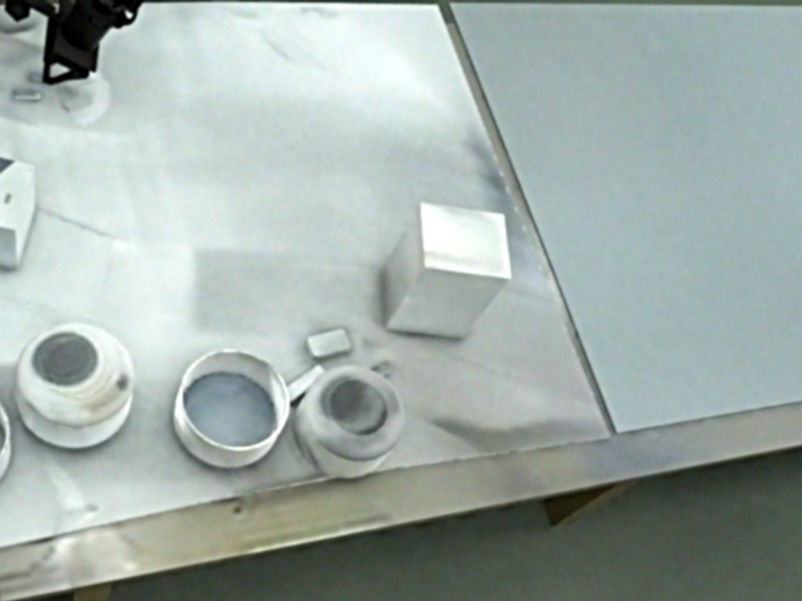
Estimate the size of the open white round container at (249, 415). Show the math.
Actual span ≈ 15.7 cm
Edges: (203, 461), (256, 356)
Span in the image = √((256 - 203)² + (461 - 356)²) = 118 px
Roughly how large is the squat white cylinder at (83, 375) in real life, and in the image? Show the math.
Actual span ≈ 14.1 cm
Edges: (15, 375), (134, 375)
Span in the image = 134 - 15 = 119 px
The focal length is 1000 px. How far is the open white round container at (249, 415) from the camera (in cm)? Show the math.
Depth = focal length × actual span / span in the image = 1000 × 15.7 / 118 = 133.1 cm
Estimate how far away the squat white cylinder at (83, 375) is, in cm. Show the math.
Depth = focal length × actual span / span in the image = 1000 × 14.1 / 119 = 118.5 cm
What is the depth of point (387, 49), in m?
1.747
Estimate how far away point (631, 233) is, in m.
1.740
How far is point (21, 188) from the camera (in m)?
1.312
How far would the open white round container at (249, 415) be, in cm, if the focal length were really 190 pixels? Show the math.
Depth = focal length × actual span / span in the image = 190 × 15.7 / 118 = 25.3 cm
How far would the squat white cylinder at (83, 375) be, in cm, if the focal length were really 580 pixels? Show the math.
Depth = focal length × actual span / span in the image = 580 × 14.1 / 119 = 68.7 cm
